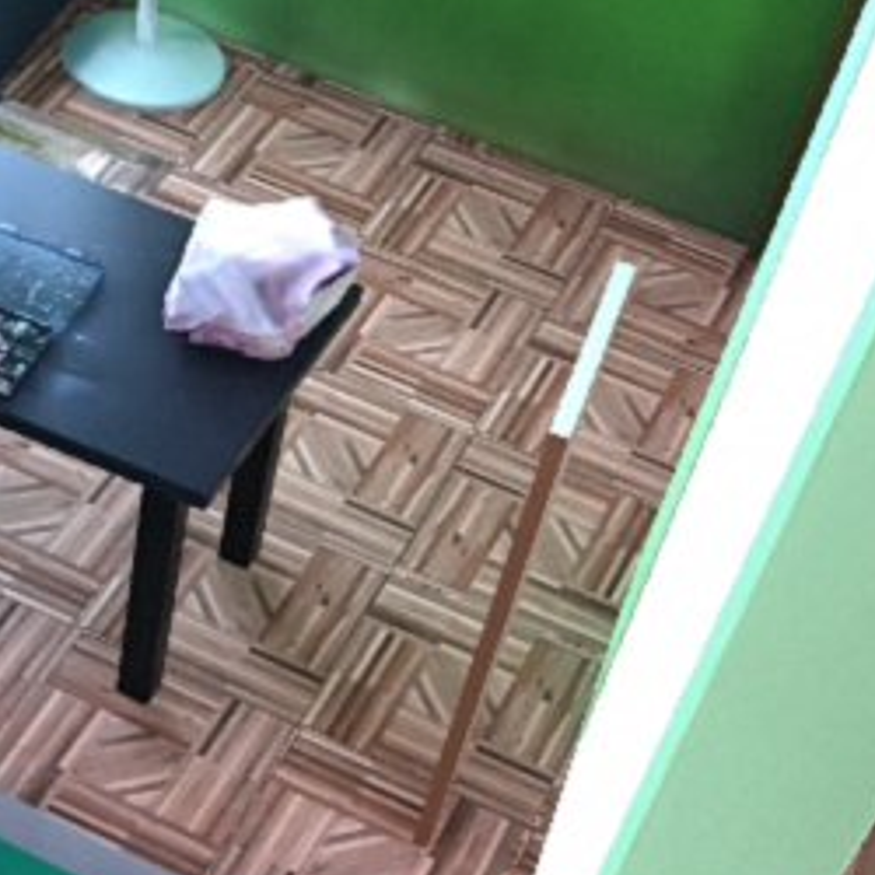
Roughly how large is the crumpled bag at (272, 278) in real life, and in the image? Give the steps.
Physical span ≈ 17.8 cm
Edges: (189, 244), (335, 304)
Span in the image = √((335 - 189)² + (304 - 244)²) = 158 px
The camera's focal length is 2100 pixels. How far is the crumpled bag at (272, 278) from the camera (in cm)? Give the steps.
Distance = focal length × physical span / span in the image = 2100 × 17.8 / 158 = 236.6 cm
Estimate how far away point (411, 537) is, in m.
2.829
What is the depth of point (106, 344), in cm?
234.9
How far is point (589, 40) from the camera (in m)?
3.185
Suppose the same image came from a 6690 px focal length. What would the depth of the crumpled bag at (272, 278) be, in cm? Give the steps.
Distance = focal length × physical span / span in the image = 6690 × 17.8 / 158 = 753.7 cm
